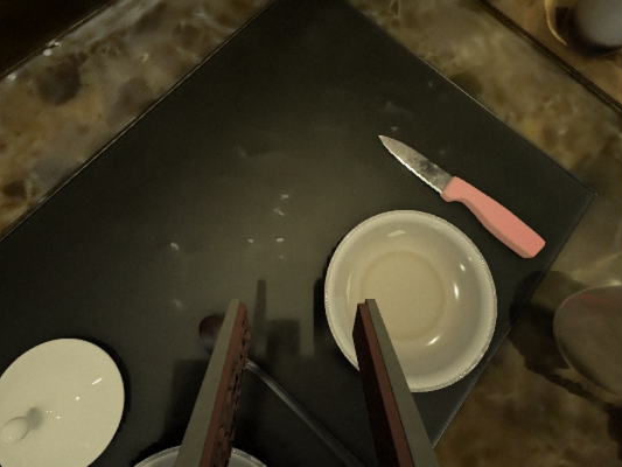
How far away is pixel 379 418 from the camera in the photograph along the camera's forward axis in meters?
0.071

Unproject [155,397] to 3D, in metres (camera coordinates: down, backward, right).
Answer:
(0.133, -0.202, -0.127)

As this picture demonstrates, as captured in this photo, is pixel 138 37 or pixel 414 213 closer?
pixel 414 213

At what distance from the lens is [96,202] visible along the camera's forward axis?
22.4cm

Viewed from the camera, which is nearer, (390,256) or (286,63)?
(390,256)

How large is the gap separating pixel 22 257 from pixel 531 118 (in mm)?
525

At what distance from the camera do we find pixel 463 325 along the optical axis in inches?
9.13

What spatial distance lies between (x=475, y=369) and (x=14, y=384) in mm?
366

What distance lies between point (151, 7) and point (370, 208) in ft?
1.064

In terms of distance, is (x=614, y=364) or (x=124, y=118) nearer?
(x=614, y=364)

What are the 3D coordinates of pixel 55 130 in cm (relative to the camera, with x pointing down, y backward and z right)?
(-10.0, -23.7, -25.0)

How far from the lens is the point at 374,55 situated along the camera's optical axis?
287 mm

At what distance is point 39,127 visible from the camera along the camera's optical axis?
0.236 meters

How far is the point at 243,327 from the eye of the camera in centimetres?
8.8

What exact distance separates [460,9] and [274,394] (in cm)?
46.7

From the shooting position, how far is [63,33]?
0.257 meters

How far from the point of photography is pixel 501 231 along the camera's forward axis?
0.253m
